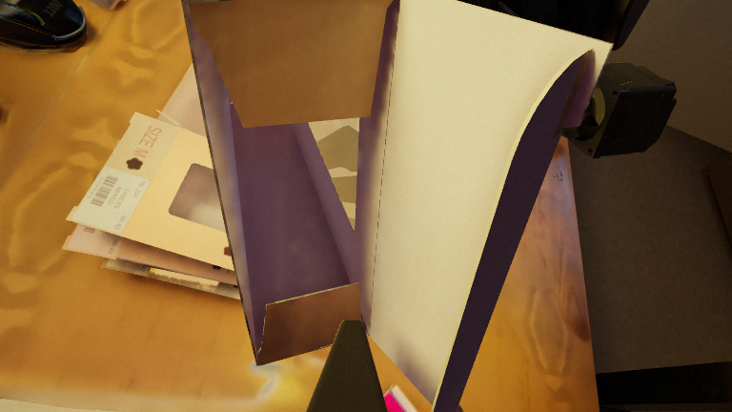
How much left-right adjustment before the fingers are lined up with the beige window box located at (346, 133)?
2 mm to the left
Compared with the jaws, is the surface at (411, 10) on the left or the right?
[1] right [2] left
1
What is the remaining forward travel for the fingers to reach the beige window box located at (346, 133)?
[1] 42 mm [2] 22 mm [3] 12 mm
1
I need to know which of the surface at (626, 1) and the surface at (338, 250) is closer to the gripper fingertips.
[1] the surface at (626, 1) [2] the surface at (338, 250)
2
